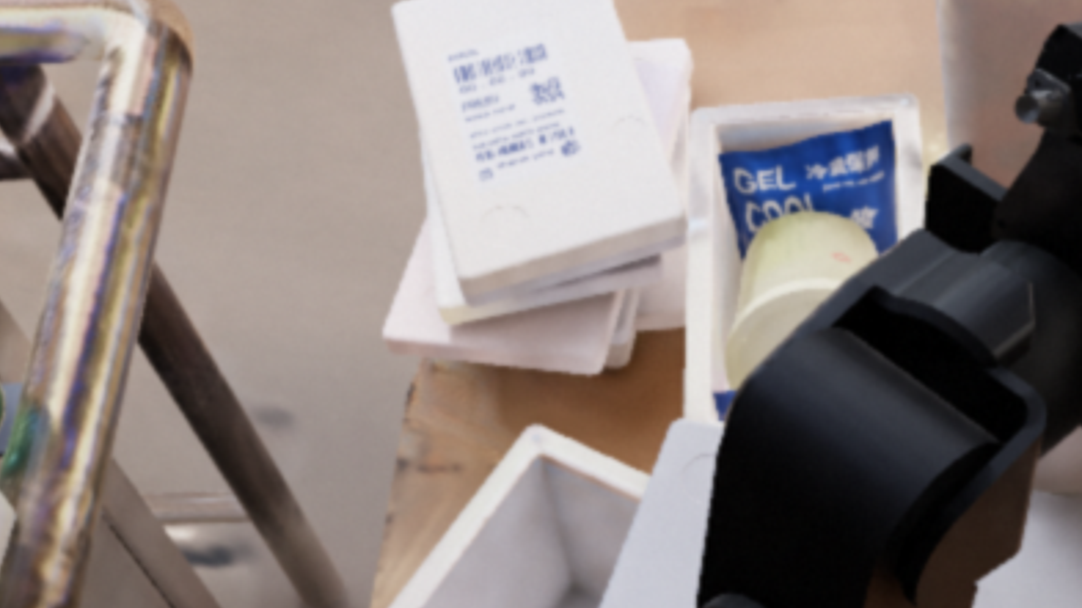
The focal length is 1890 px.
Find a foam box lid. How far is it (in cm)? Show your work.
Position in the image: (499, 64)
Edge pixels: (427, 151), (643, 92)
Size in the image = √((643 - 427)² + (151 - 92)²) = 224 px
Physical size ≈ 14.4 cm
Depth = focal length × physical size / size in the image = 1890 × 14.4 / 224 = 121.5 cm
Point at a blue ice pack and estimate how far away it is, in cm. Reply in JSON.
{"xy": [841, 180], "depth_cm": 121.3}
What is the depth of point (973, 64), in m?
0.655
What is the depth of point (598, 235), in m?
1.157
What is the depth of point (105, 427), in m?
1.147
